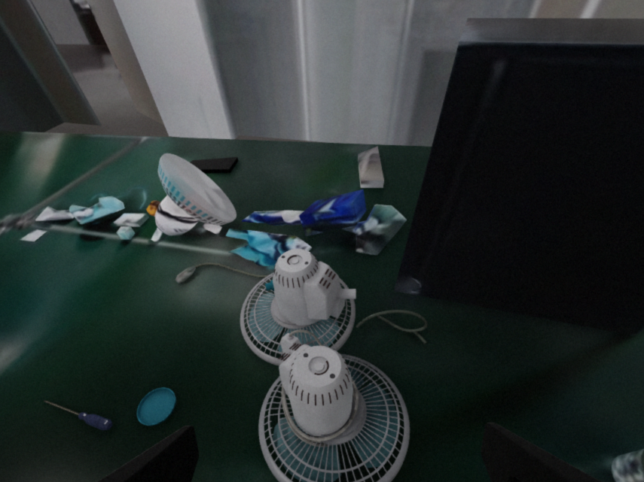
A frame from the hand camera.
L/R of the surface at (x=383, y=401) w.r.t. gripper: right
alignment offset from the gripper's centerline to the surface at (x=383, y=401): right 3.4 inches, then down 8.9 inches
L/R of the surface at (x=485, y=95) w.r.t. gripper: right
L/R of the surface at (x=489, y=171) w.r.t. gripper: right
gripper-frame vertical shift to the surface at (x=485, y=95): up 7.6 inches
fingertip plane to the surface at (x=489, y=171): 13.3 inches
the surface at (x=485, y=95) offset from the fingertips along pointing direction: 11.8 inches
